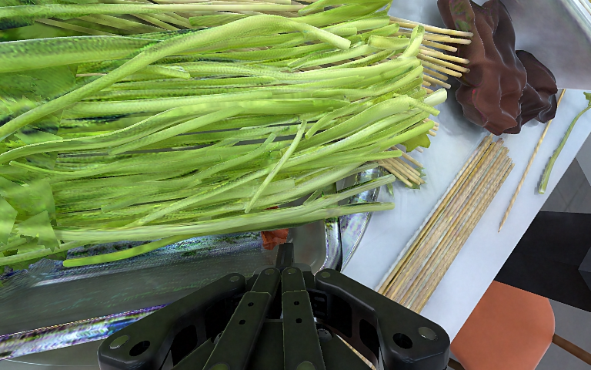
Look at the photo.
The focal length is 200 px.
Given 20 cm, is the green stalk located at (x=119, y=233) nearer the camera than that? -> yes
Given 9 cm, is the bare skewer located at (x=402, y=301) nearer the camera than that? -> no
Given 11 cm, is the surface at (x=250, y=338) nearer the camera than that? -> yes
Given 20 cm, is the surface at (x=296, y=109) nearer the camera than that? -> yes
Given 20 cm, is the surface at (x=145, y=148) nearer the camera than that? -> yes
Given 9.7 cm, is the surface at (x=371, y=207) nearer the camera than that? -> no
